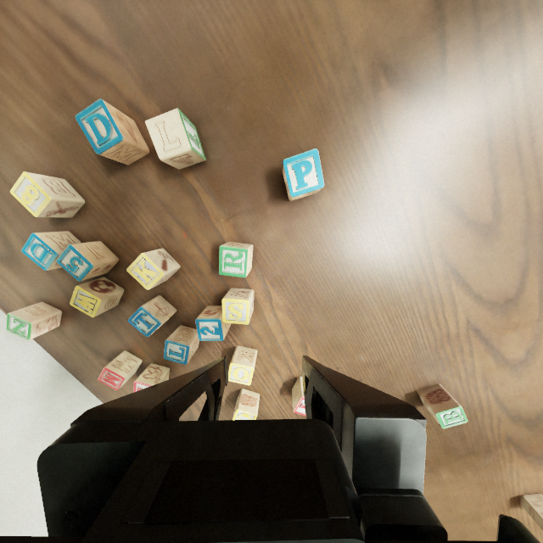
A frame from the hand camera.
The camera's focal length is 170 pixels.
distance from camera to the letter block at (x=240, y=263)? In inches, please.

Roughly 6.6 inches.

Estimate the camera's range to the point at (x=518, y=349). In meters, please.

Maybe 0.209 meters.

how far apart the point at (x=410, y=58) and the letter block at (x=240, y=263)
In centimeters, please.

~22.3 centimeters

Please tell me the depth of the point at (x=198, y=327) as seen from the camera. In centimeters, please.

Close to 19.3 centimeters.

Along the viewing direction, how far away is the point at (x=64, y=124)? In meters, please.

I'd estimate 0.169 meters.

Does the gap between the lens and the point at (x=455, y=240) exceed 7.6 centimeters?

Yes.

